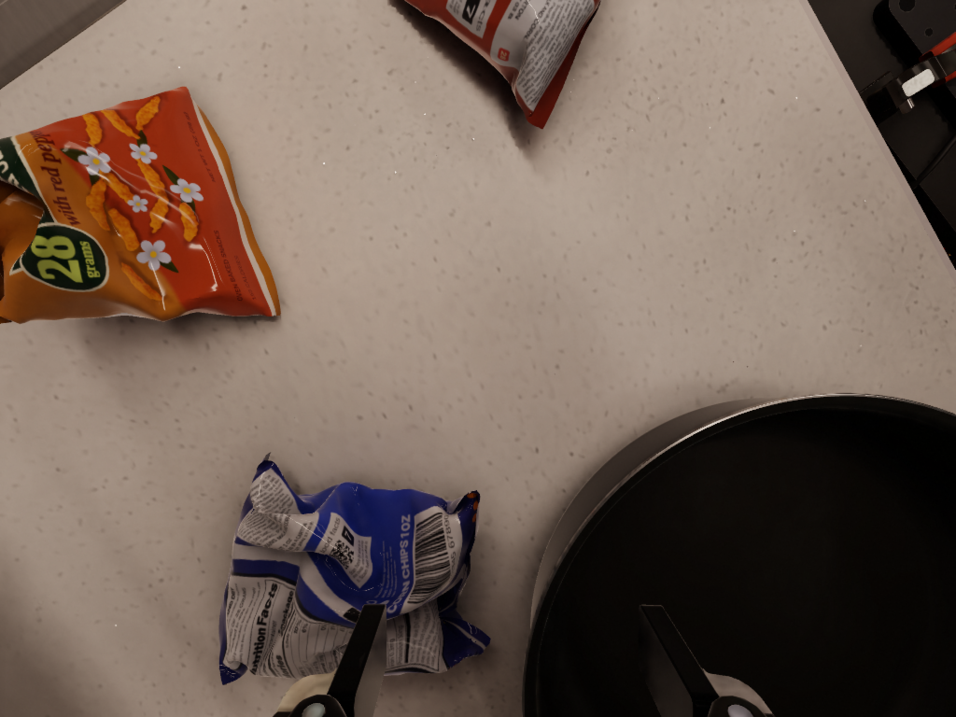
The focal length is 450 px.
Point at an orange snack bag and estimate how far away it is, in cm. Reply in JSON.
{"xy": [150, 178], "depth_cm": 20.2}
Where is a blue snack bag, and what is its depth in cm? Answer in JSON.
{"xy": [297, 612], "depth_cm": 20.5}
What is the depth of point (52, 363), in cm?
25.0
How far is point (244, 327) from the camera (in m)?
0.249
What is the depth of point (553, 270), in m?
0.248
